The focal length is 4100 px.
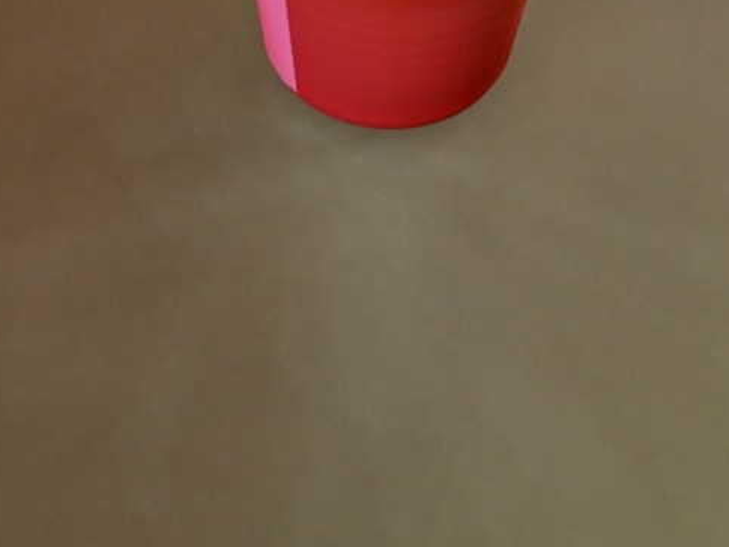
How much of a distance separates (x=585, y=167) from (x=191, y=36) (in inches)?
3.68

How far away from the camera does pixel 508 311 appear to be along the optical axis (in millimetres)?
864

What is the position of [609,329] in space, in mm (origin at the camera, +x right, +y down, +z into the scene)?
(52, 12, 862)

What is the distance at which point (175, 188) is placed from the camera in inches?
34.72

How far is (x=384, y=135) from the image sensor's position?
2.930 ft

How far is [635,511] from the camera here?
0.833m

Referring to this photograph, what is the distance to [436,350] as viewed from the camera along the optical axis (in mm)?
857

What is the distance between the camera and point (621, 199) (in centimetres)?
88.4

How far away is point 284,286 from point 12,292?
2.26 inches

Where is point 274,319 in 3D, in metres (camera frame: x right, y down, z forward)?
(-0.019, 0.010, 0.861)

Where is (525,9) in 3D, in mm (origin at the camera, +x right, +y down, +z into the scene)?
(36, -59, 918)

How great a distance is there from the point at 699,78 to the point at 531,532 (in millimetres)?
130

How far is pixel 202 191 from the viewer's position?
2.892 feet

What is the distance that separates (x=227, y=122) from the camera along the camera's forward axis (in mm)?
894

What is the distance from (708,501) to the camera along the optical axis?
835 mm
